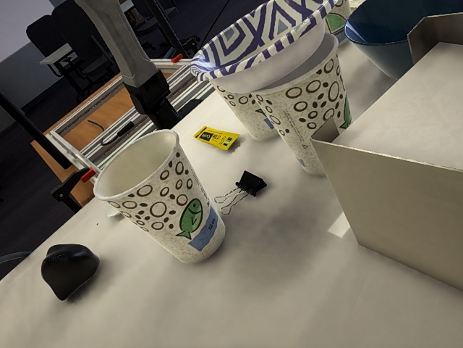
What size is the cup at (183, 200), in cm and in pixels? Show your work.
Actual size ≈ 13.0 cm
Opposite edges: (119, 152), (224, 231)
Size in pixels = √((224 - 119)² + (231 - 152)²) = 131 px
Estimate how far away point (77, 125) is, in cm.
144.8
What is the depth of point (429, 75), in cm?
25.1
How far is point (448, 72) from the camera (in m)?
0.25
